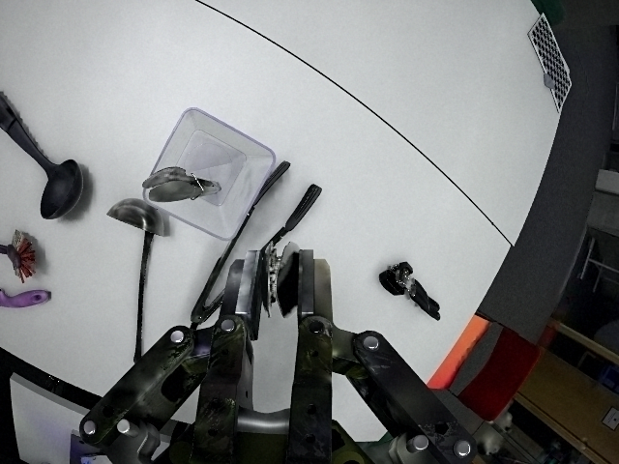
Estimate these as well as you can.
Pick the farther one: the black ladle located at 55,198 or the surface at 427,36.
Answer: surface at 427,36
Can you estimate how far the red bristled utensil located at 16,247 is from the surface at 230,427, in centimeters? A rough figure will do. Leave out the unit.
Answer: 50
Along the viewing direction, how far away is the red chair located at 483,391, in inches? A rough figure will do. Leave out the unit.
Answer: 48
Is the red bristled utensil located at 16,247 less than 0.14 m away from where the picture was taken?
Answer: no
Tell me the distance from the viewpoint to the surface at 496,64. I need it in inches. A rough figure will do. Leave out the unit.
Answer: 22
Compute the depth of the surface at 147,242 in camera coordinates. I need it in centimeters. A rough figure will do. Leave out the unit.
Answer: 41
